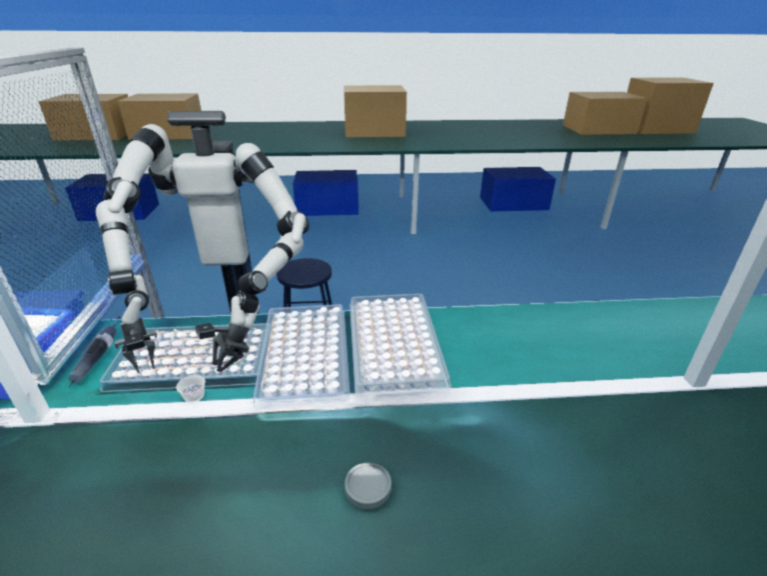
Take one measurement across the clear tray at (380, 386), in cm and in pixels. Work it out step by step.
Real size ~ 25.6 cm
Edge pixels: (352, 346), (437, 341)
Apparent size = sqrt((437 - 352)**2 + (346 - 341)**2) = 85 px
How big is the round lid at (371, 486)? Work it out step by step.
Real size ~ 10.2 cm
Edge pixels: (344, 486), (391, 486)
Apparent size = 391 - 344 = 47 px
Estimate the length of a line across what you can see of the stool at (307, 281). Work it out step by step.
Real size ~ 25.2 cm
Edge pixels: (280, 283), (328, 280)
Apparent size = sqrt((328 - 280)**2 + (283 - 280)**2) = 48 px
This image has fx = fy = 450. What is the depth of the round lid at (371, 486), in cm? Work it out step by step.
Depth = focal length * real size / apparent size = 450 * 10.2 / 47 = 97.7 cm
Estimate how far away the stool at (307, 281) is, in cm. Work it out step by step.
Depth = focal length * real size / apparent size = 450 * 25.2 / 48 = 236.2 cm
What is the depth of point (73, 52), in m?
1.427
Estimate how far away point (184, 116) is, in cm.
144.5
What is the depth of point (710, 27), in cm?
55.6
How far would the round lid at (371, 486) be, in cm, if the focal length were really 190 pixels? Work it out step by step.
Depth = focal length * real size / apparent size = 190 * 10.2 / 47 = 41.2 cm
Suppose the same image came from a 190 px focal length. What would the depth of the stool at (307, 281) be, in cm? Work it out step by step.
Depth = focal length * real size / apparent size = 190 * 25.2 / 48 = 99.8 cm
